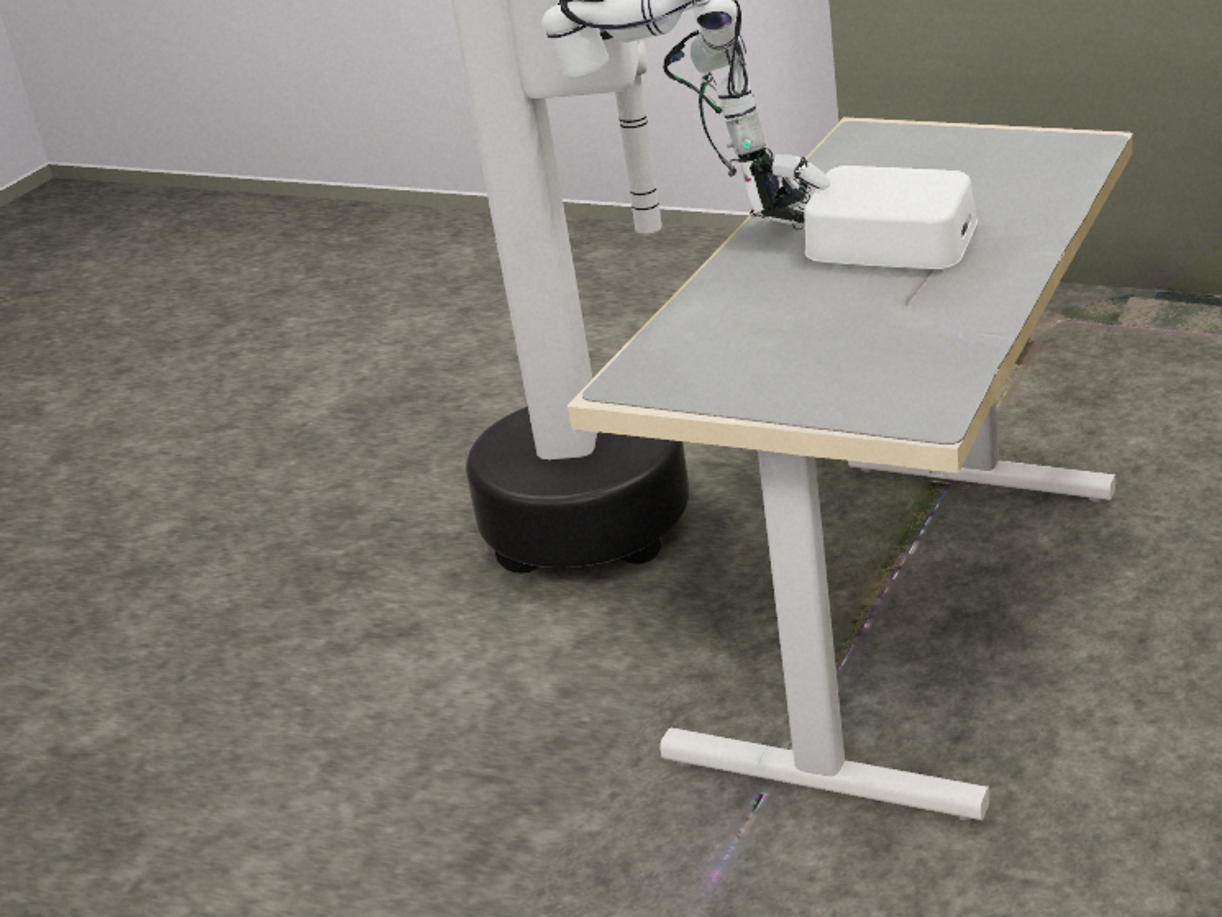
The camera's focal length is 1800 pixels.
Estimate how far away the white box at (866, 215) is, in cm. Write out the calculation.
Real size ≈ 30.1 cm
Edge pixels: (805, 213), (977, 221)
Size in pixels = √((977 − 805)² + (221 − 213)²) = 172 px
Distance from the camera = focal length × real size / size in pixels = 1800 × 30.1 / 172 = 315.0 cm
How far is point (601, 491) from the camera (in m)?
3.54
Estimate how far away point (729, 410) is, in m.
2.64
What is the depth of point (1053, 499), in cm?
378.1
